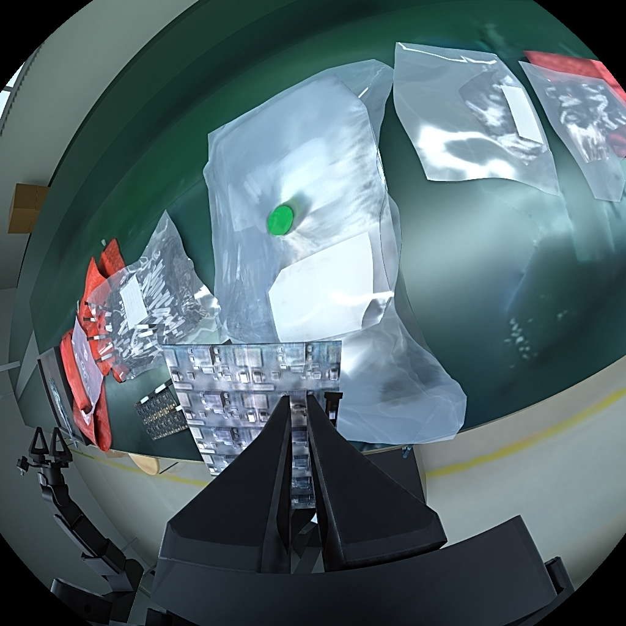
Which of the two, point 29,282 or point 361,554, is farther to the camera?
point 29,282

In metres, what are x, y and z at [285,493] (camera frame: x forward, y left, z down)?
(0.079, 0.010, 0.065)

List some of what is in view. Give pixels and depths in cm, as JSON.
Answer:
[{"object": "large red sheet", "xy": [96, 426], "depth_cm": 46.1}, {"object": "large clear bag", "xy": [268, 213], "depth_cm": 18.9}]

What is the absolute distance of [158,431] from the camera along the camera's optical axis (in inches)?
14.09

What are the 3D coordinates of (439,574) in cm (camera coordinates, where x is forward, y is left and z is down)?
(2.4, -2.1, 4.3)

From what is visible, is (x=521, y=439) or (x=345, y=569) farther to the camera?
(x=521, y=439)

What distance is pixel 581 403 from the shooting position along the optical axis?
694 millimetres

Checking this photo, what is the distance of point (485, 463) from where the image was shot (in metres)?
0.880

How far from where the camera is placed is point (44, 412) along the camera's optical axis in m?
0.813

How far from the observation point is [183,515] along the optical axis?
0.036 m

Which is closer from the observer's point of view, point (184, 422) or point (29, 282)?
point (184, 422)

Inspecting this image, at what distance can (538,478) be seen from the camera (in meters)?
0.782

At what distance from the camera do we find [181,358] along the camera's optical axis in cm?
9.7

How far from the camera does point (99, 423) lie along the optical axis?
0.457m

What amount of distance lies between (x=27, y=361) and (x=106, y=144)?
142.4cm

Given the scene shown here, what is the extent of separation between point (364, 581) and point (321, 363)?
80 millimetres

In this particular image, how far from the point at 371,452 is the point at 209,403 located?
0.205 metres

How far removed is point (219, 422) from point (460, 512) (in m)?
1.515
